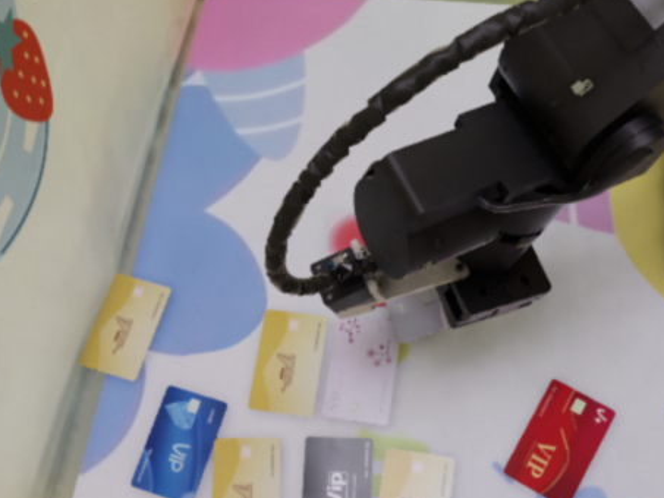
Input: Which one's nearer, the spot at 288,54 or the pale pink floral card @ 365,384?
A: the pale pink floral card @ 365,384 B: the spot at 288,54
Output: A
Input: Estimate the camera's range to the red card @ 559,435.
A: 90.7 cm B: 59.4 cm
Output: B
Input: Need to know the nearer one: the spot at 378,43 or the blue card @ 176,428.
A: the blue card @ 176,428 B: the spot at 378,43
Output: A
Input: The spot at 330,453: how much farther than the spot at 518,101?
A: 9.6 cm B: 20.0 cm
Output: B
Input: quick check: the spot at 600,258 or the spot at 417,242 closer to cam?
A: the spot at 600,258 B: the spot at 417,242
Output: B
